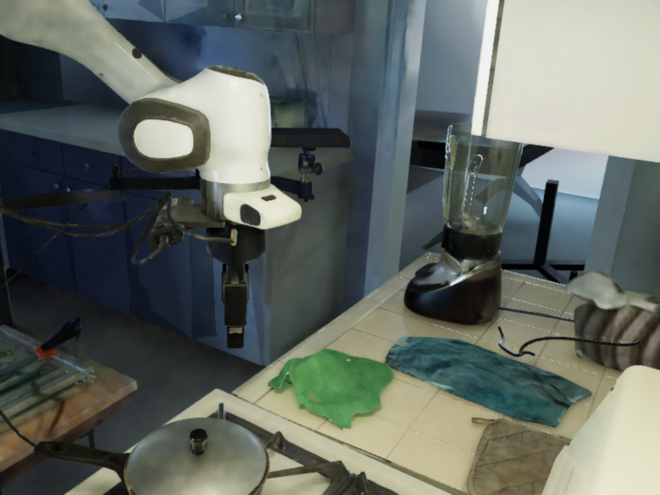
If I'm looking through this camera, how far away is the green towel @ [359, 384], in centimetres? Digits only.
100
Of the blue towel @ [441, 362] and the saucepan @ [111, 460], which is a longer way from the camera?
blue towel
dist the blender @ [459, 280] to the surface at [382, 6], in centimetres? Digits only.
164
